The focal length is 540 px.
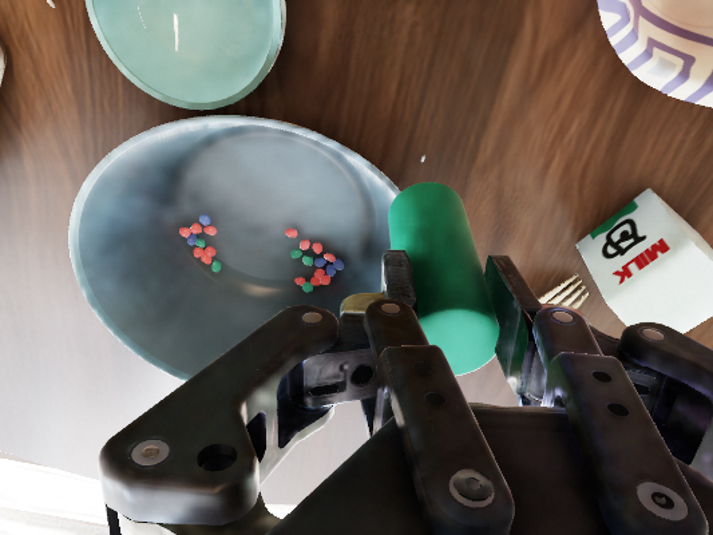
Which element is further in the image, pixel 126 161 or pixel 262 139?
pixel 262 139

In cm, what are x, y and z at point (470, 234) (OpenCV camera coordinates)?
(3.8, -1.1, 18.2)

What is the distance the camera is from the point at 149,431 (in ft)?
0.280

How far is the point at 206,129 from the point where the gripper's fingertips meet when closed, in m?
0.147

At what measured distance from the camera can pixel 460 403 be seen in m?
0.089

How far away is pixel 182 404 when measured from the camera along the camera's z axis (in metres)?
0.092

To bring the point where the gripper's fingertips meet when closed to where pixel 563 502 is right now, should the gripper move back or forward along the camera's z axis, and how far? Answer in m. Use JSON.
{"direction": "back", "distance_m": 0.094}

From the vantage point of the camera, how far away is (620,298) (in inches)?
11.06

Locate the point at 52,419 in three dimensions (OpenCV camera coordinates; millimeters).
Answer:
(-248, 124, 442)

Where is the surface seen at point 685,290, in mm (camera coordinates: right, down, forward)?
(161, 11, 265)

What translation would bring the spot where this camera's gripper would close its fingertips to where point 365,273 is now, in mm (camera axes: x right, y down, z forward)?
(-22, 0, 150)

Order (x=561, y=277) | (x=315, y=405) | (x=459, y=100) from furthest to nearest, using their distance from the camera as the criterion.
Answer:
(x=561, y=277) → (x=459, y=100) → (x=315, y=405)

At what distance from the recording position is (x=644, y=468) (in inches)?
3.06

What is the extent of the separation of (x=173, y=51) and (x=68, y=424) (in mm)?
340

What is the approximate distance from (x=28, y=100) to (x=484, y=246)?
0.860 ft

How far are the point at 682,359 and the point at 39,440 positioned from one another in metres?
0.501

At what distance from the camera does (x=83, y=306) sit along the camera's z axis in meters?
0.365

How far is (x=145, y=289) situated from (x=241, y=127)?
105 millimetres

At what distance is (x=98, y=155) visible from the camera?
0.296m

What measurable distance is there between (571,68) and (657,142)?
6.7 cm

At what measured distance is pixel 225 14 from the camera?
0.242m

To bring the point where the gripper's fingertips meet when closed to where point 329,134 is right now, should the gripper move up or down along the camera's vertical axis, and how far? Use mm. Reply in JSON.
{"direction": "up", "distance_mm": 74}

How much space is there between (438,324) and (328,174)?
16.7 cm

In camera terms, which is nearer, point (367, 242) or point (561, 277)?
point (367, 242)

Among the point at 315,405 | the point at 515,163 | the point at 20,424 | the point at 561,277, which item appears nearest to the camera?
the point at 315,405

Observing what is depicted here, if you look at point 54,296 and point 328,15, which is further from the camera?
point 54,296

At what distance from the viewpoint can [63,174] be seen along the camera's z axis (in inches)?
11.94
